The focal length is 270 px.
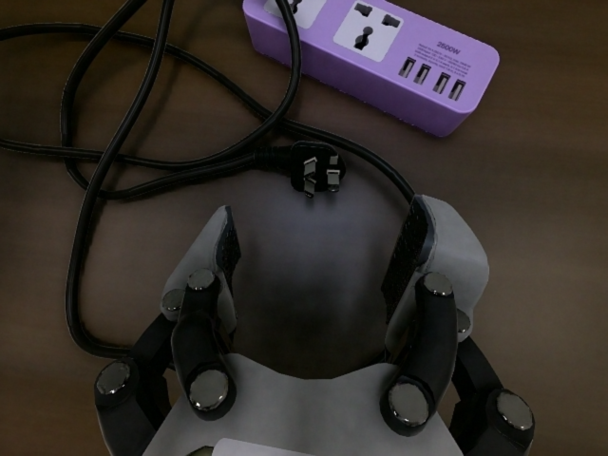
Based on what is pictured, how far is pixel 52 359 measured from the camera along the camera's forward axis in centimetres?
17.8

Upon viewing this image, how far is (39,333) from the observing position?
0.592ft

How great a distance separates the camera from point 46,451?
169mm

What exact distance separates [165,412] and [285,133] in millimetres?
170

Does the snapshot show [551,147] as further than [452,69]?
Yes

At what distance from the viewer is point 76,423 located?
17.1 centimetres

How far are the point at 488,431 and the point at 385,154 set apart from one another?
16.0 cm

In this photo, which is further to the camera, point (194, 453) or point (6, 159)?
point (6, 159)

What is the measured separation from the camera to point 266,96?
0.200 metres

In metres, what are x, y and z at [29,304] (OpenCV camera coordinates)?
(-0.184, 0.051, 0.183)

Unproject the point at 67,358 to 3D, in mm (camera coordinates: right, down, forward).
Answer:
(-153, 85, 177)

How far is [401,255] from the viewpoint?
11.0cm

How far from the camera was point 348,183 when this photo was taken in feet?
0.615

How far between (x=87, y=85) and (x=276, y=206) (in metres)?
0.173

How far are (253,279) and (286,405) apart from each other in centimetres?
12.3

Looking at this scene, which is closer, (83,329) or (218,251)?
(218,251)

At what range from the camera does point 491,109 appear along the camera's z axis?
0.628 ft

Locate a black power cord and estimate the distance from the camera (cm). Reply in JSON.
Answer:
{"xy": [67, 100], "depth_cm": 19.1}
